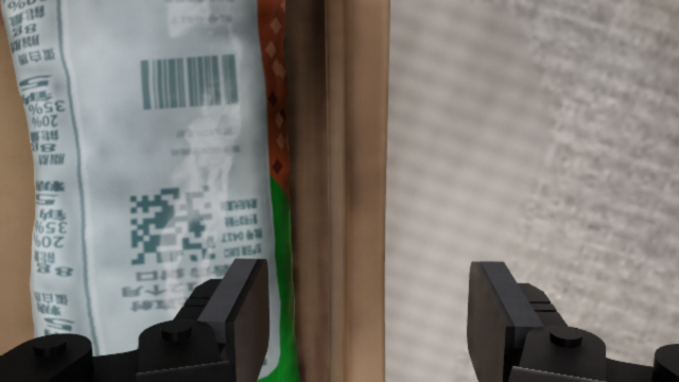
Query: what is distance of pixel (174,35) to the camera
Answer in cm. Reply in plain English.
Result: The depth is 21.3 centimeters.
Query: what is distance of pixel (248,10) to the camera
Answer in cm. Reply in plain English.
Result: The depth is 21.8 centimeters.
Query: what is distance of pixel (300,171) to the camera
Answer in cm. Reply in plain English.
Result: The depth is 24.4 centimeters.
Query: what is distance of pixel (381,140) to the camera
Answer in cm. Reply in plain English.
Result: The depth is 13.9 centimeters.
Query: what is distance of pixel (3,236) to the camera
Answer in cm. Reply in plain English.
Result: The depth is 25.4 centimeters.
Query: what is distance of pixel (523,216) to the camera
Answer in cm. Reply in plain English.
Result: The depth is 24.9 centimeters.
